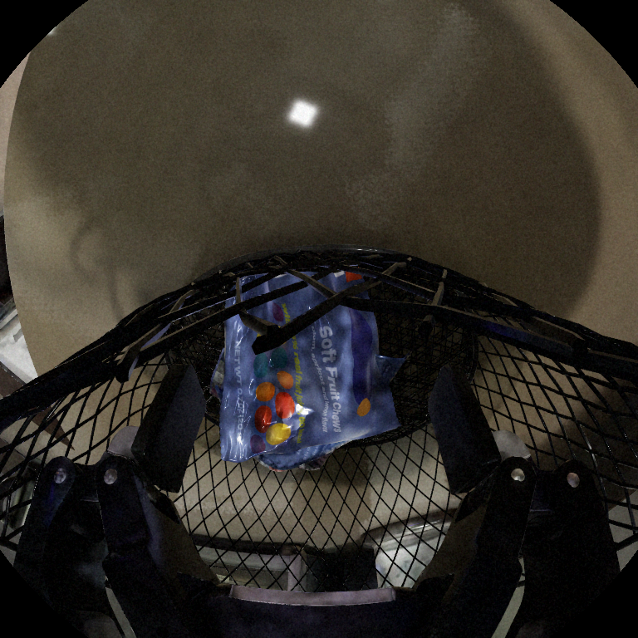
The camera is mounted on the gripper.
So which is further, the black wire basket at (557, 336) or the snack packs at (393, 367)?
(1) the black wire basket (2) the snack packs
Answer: (2)
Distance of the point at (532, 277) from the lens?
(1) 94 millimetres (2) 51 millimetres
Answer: (1)
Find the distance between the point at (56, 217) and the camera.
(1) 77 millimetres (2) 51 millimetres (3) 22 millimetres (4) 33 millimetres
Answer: (1)
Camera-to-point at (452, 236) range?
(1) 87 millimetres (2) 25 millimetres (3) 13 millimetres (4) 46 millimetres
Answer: (1)
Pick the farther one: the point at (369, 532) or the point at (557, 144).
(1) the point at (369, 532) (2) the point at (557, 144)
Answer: (1)
